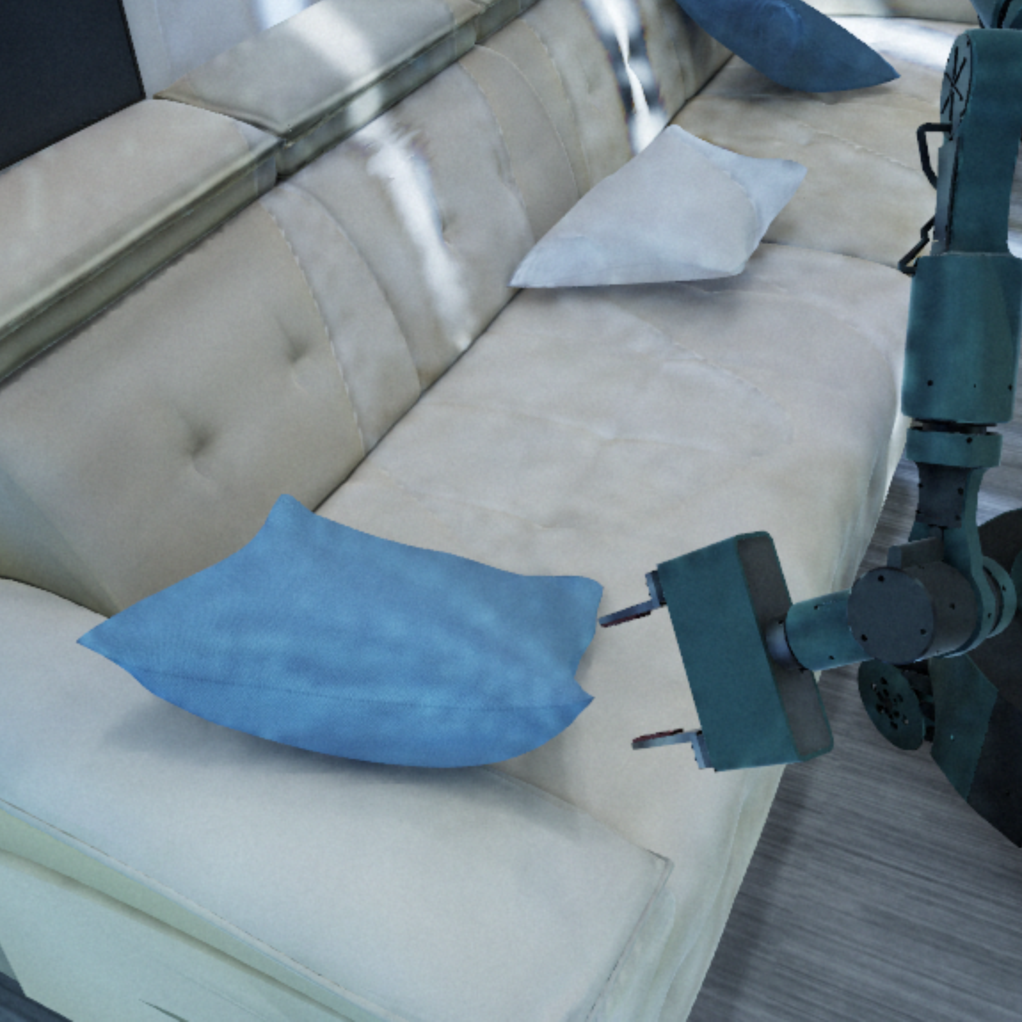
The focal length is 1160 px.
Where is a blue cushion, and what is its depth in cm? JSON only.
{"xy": [406, 619], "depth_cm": 98.0}
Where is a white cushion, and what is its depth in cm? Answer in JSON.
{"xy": [678, 219], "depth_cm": 177.6}
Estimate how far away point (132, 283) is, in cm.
138.7
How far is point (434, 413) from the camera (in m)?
1.673
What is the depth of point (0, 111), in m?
1.412
